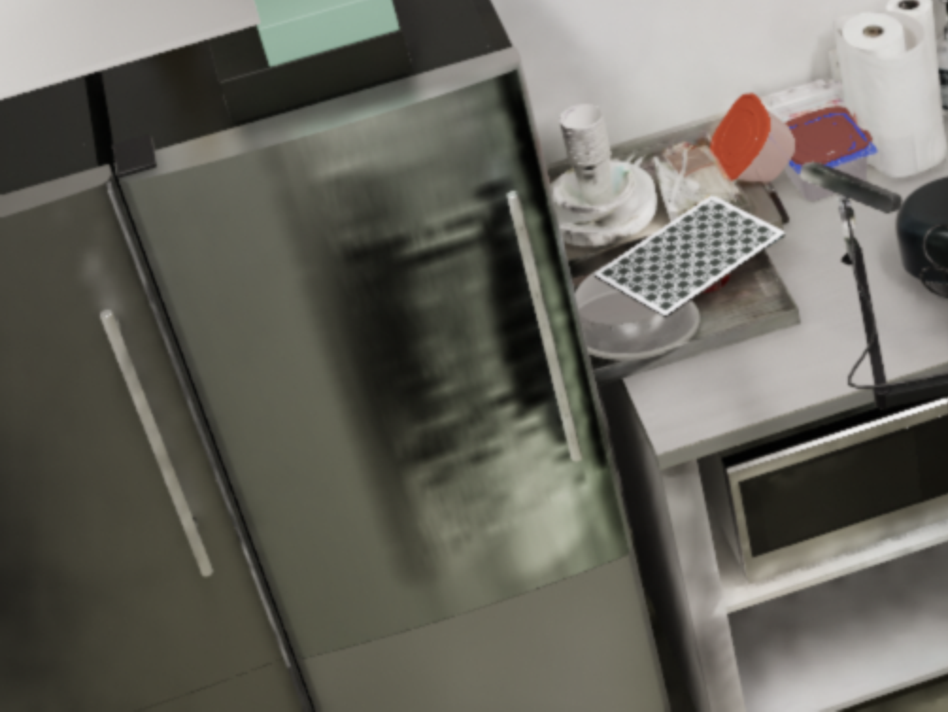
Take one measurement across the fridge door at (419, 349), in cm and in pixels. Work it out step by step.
Real span ≈ 62.9 cm
Edge pixels: (204, 412), (577, 304)
Apparent span = √((577 − 204)² + (412 − 304)²) = 388 px
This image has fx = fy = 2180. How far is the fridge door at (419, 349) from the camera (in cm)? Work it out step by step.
Distance = focal length × real span ÷ apparent span = 2180 × 62.9 ÷ 388 = 353.4 cm
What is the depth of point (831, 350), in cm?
388.0
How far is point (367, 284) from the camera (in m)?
3.437
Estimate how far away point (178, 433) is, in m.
3.533
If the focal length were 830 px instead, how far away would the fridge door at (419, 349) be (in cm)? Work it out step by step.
Distance = focal length × real span ÷ apparent span = 830 × 62.9 ÷ 388 = 134.6 cm
